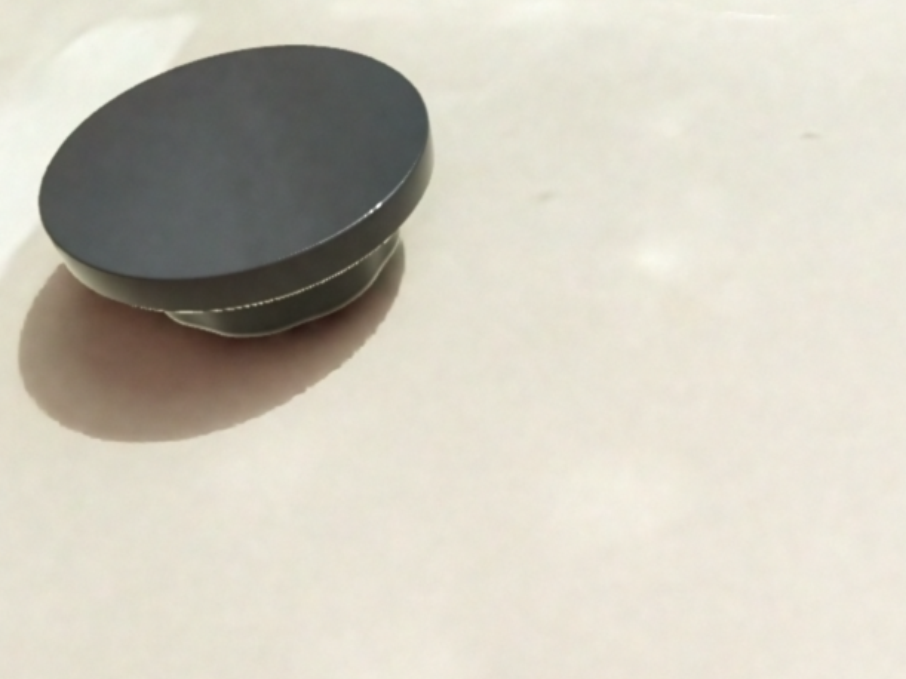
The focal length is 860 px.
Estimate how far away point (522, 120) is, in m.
0.160
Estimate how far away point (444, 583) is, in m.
0.096
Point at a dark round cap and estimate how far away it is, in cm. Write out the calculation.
Location: (209, 166)
Edge pixels: (59, 255), (431, 131)
Apparent size = √((431 − 59)² + (255 − 131)²) = 392 px
True size ≈ 4.9 cm
Depth = focal length × true size / apparent size = 860 × 4.9 / 392 = 10.8 cm
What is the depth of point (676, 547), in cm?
9.8
